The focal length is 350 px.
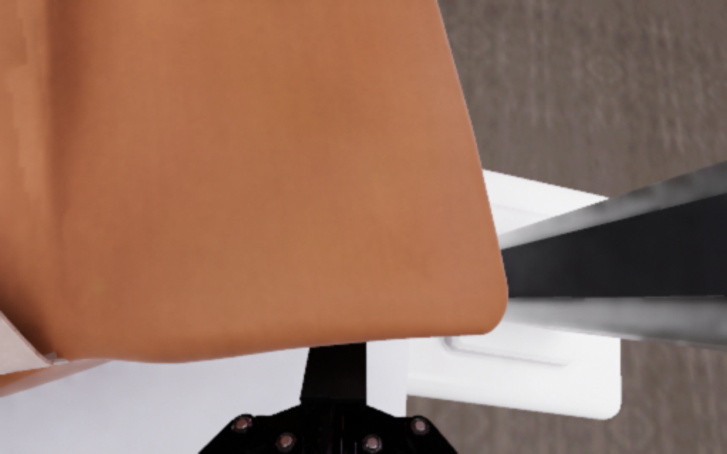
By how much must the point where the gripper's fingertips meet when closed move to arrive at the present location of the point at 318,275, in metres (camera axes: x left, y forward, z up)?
(0.002, -0.037, 0.027)

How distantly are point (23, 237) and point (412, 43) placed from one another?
0.088 metres

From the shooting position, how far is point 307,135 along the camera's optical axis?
7.2 centimetres

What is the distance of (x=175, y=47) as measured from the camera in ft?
0.236

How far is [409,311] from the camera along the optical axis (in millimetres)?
71

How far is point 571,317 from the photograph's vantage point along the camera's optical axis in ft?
1.523

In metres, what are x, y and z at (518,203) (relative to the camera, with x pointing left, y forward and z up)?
(-0.340, 0.770, 0.051)

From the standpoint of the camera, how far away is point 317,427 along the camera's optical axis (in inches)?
2.99

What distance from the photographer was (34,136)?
66mm

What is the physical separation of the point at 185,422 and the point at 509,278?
1.805 ft

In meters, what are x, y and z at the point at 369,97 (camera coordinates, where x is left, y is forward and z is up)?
(-0.001, 0.078, 0.029)

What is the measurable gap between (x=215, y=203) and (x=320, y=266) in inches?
0.90

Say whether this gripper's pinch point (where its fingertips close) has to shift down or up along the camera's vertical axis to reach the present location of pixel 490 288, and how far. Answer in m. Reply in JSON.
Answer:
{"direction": "up", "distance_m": 0.023}

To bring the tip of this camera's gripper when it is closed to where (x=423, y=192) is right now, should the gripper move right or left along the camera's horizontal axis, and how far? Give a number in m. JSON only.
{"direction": "right", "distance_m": 0.020}

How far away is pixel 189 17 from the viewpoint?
0.242 feet

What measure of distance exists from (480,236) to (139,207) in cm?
6.8

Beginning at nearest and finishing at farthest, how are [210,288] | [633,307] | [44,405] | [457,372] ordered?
1. [210,288]
2. [44,405]
3. [633,307]
4. [457,372]

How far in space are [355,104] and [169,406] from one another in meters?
0.200

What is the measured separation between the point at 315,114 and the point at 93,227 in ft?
0.151

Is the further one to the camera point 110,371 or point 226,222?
point 110,371

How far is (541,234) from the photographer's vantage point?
556 mm

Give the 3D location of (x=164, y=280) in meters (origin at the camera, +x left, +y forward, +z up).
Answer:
(0.034, 0.061, -0.009)

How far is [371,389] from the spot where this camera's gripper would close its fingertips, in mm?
125

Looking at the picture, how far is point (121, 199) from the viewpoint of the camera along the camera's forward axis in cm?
6.3

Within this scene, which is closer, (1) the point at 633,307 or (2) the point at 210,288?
(2) the point at 210,288

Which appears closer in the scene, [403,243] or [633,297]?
[403,243]

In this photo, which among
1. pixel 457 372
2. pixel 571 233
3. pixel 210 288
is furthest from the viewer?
pixel 457 372
